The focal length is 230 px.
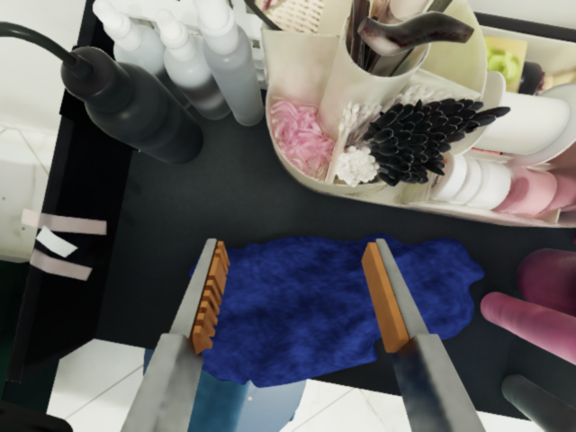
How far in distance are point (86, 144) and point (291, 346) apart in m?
0.26

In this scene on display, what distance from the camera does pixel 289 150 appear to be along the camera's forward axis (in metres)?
0.22

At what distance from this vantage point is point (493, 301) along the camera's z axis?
0.782 feet

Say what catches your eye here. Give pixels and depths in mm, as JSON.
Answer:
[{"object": "small grey bottle", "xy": [529, 396], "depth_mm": 223}, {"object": "black squeeze bottle", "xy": [151, 129], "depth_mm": 174}, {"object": "small pink bottle", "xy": [536, 331], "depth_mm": 193}, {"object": "white cotton swabs", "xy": [357, 163], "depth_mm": 157}]

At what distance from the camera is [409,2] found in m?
0.11

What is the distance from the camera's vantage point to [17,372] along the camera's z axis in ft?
0.60

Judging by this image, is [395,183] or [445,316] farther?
[445,316]

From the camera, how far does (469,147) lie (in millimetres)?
171

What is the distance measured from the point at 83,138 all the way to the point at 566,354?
1.390 ft

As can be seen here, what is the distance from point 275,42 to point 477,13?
0.18m

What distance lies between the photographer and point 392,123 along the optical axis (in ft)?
0.48

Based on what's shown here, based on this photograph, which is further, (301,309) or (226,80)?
(301,309)

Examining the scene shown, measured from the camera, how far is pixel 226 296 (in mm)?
226

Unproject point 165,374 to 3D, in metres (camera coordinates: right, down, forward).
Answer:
(-0.032, 0.041, 0.059)

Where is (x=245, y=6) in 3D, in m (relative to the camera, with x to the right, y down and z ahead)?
(-0.035, -0.169, 0.185)

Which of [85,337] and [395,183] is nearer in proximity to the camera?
[395,183]

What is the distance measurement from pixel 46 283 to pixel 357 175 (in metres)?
0.26

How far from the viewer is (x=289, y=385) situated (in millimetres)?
714
